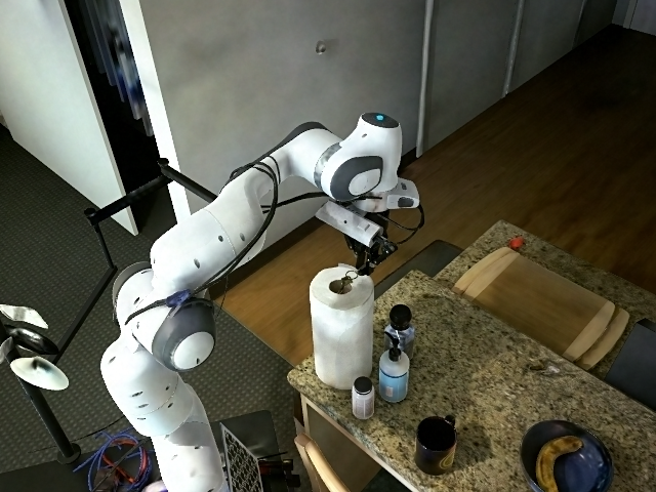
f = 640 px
The distance between the camera and the black mug @ (435, 446) comes out to 4.5 ft.
From where the picture was taken, point (639, 377) is about 4.9 ft away.
Straight-line distance, the black mug @ (435, 446) to the calibration board @ (238, 467): 1.5 ft.
The range from the camera to the calibration board @ (238, 467) is 4.7 ft.
The nearer to the camera, of the white oval disc @ (30, 366) and the cutting board @ (593, 357), is the white oval disc.
